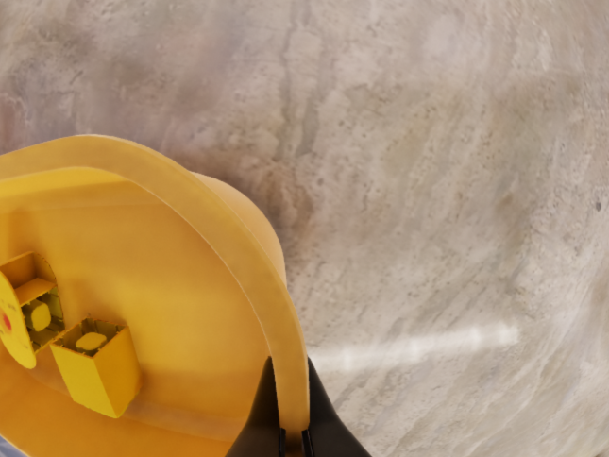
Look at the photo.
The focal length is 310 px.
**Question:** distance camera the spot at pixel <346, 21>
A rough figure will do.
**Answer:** roughly 10 cm

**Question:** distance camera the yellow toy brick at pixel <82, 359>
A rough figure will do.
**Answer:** roughly 10 cm

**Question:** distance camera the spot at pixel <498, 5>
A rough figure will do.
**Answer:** roughly 9 cm

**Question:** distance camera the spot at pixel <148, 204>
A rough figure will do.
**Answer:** roughly 12 cm

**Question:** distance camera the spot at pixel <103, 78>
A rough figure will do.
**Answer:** roughly 11 cm

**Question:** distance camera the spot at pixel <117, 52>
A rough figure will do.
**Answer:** roughly 11 cm

